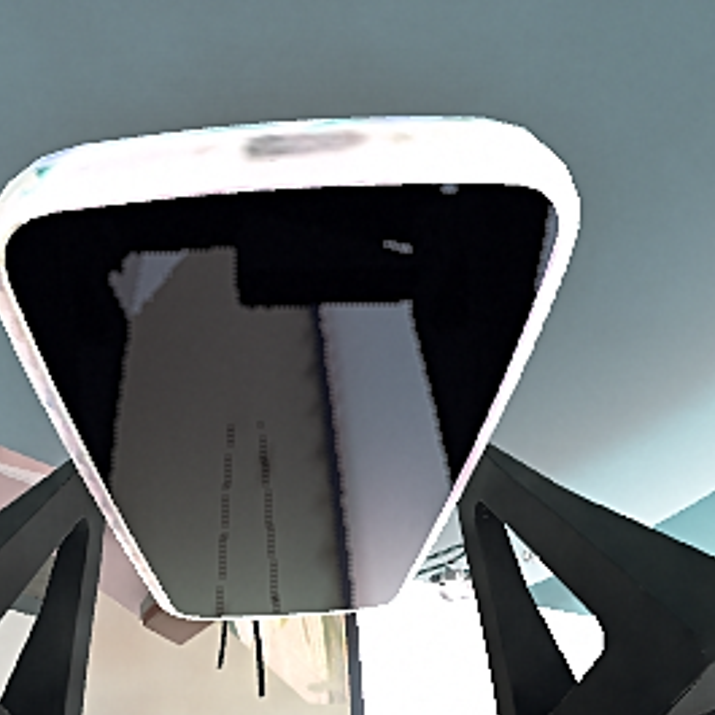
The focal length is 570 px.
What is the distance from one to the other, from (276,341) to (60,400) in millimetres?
36

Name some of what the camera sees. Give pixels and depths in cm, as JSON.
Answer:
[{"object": "white phone", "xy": [233, 346], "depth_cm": 7.5}]

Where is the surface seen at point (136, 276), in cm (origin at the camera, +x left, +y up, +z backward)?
(2.6, 1.0, -6.3)

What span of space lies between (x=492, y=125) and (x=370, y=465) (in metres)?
0.06

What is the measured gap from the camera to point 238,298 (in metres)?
0.07

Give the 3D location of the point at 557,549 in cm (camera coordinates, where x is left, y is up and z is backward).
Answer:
(-3.1, -2.9, -8.0)

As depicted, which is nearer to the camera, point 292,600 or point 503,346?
point 503,346

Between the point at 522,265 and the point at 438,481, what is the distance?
0.05 m

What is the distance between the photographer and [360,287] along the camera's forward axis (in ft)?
0.23

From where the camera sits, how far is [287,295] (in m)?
0.07

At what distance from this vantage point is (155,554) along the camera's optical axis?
0.12 meters

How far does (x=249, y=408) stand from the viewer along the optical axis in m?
0.09

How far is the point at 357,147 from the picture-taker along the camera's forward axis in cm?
5.7

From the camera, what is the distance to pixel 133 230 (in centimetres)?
5.8

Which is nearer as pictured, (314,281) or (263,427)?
(314,281)

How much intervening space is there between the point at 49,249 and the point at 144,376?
0.03 meters

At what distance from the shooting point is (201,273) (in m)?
0.07

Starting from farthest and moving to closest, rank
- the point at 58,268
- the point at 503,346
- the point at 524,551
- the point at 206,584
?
the point at 524,551 > the point at 206,584 > the point at 503,346 > the point at 58,268
